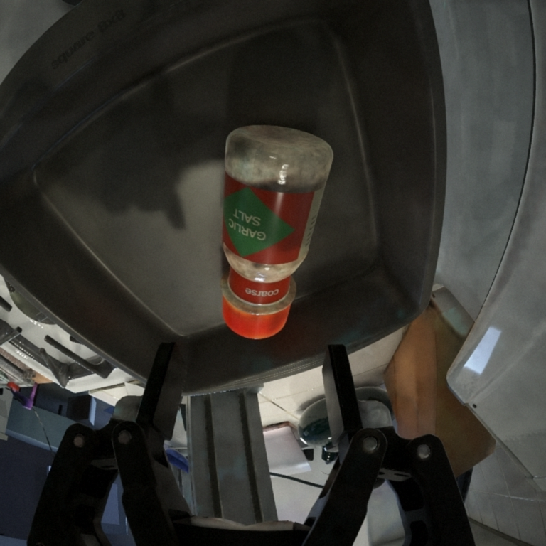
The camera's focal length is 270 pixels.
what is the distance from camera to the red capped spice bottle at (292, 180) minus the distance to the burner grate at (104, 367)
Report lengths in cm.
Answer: -17.7 cm
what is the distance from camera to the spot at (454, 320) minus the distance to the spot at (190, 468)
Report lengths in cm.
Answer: 3.5 cm
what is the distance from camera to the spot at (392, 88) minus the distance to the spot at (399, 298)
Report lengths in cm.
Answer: -9.8 cm
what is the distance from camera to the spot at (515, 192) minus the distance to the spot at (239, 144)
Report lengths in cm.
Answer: 2.5 cm
